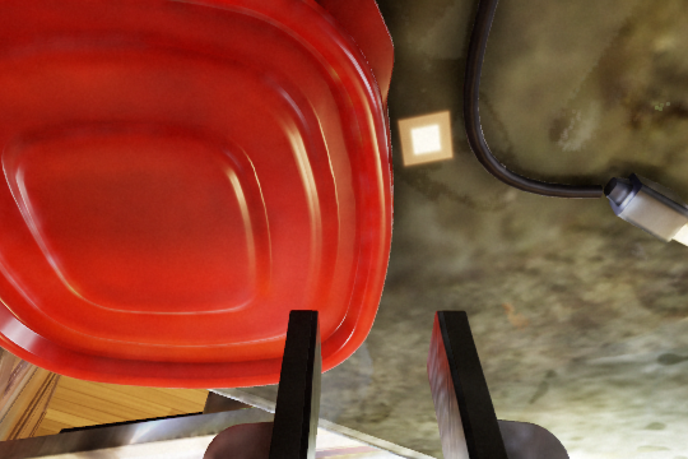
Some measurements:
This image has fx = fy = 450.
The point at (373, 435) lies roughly 14.4 centimetres from the fingertips.
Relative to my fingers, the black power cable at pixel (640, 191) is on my right.
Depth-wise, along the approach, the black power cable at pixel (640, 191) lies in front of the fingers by 4.2 centimetres.
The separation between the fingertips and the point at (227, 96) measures 7.6 centimetres.
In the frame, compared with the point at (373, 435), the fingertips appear higher.
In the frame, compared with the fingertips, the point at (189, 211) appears higher.
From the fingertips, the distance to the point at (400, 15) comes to 8.3 centimetres.
